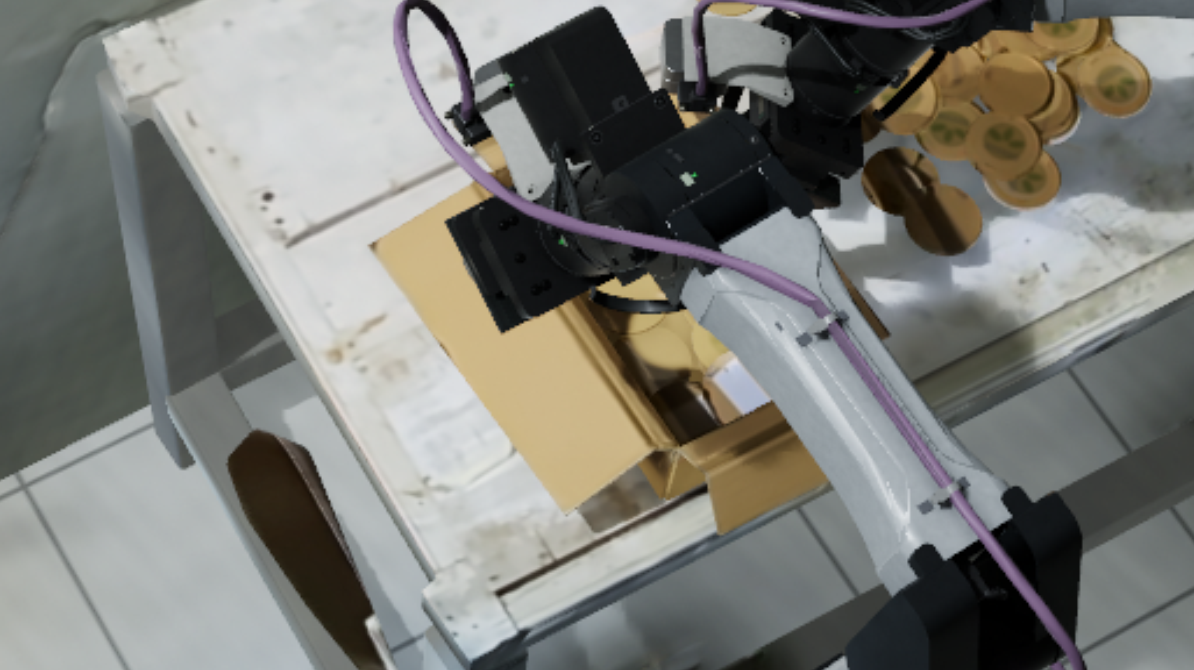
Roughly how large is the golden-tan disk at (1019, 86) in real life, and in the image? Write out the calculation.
Physical span ≈ 5.4 cm
Edges: (977, 86), (1054, 86)
Span in the image = 1054 − 977 = 77 px
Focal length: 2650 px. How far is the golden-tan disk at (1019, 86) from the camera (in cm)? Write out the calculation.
Depth = focal length × physical span ÷ span in the image = 2650 × 5.4 ÷ 77 = 185.8 cm
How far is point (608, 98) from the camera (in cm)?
127.5
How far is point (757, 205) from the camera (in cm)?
124.2
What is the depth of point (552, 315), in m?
1.71
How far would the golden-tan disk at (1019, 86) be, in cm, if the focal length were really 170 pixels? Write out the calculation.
Depth = focal length × physical span ÷ span in the image = 170 × 5.4 ÷ 77 = 11.9 cm
